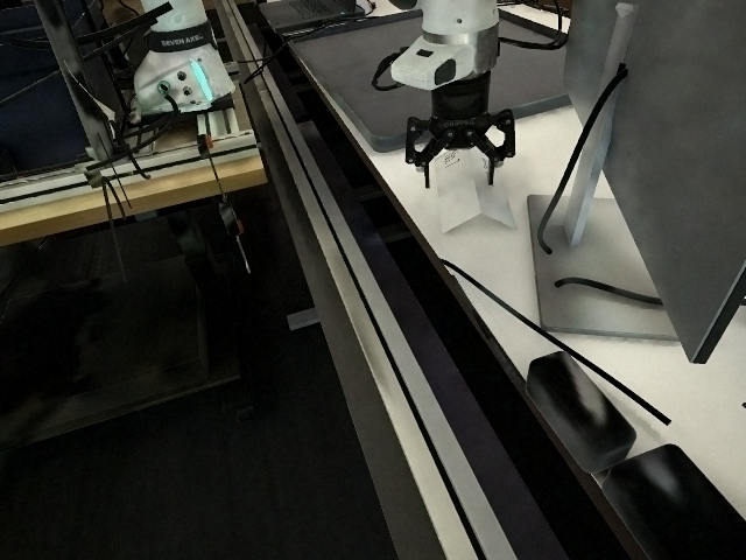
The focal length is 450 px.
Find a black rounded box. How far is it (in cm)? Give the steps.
Location: (563, 390)
Opposite edges: (552, 429), (602, 392)
Size in the image = sqrt((602 - 552)^2 + (429 - 392)^2) = 62 px
True size ≈ 5.4 cm
Distance from the camera = focal length * true size / size in the image = 450 * 5.4 / 62 = 39.2 cm
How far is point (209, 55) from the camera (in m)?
0.924
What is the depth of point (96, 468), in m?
1.219
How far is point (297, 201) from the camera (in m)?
1.045
